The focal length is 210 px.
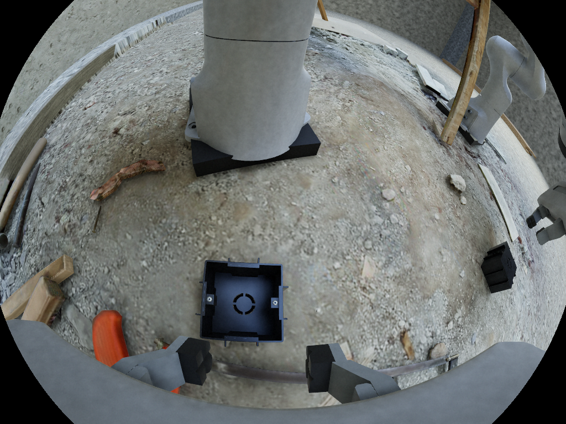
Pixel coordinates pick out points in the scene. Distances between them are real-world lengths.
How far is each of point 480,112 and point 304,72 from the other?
2.240 ft

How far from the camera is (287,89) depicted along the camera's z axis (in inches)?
7.32

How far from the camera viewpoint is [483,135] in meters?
0.44

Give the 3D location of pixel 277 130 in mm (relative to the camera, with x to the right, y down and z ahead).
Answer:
(-6, -94, 223)

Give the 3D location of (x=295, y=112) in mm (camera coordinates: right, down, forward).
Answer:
(16, -121, 230)

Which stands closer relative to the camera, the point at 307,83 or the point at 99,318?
the point at 99,318

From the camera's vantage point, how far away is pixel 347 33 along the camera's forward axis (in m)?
0.75

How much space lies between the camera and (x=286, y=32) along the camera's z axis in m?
0.13

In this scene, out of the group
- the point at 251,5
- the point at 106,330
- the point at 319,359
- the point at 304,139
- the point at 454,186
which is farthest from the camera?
the point at 454,186

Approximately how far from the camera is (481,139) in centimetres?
45.1

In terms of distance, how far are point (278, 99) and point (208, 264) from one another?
0.17 meters

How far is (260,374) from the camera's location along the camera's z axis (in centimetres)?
14.4

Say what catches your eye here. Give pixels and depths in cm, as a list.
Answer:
- wooden plank [470, 77]: 22.6 cm
- reddish-brown crumpled scrap [136, 167]: 22.8 cm
- black plastic electrical box [267, 312]: 18.3 cm
- white tile [510, 222]: 31.9 cm

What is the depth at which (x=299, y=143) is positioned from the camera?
26.2 cm

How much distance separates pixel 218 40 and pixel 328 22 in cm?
125.2

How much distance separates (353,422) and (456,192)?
0.42 metres

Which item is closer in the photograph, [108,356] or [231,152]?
[108,356]

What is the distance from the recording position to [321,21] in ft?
2.69
